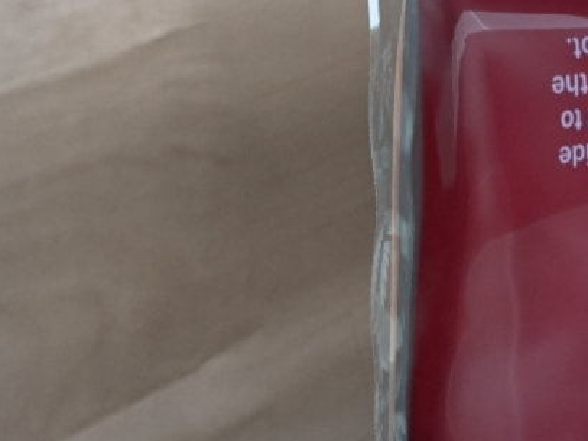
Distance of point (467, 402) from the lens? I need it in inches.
About 4.2 in

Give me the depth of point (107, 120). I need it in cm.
About 13.9 cm

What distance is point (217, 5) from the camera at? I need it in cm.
About 14.5 cm

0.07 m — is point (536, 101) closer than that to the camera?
Nope

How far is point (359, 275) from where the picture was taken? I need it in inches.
About 6.6 in

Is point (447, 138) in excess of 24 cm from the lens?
Nope

